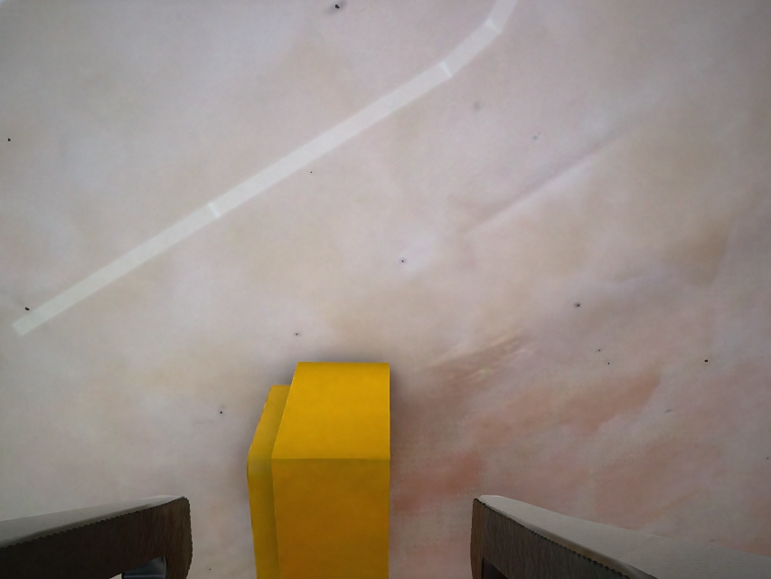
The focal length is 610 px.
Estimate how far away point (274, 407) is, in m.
0.116
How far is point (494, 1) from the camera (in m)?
0.102
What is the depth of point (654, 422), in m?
0.133
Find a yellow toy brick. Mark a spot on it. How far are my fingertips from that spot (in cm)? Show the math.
Where the fingertips would meet: at (330, 533), depth ~ 11.6 cm
Yellow toy brick: at (338, 461), depth ~ 9.8 cm
Forward = object depth - fingertip depth = 9.8 - 11.6 = -1.8 cm
Right of the fingertips ~ 0.3 cm
Down from the fingertips ~ -1.9 cm
Straight-line distance = sqrt(forward**2 + right**2 + down**2) = sqrt((-1.8)**2 + 0.3**2 + (-1.9)**2) = 2.6 cm
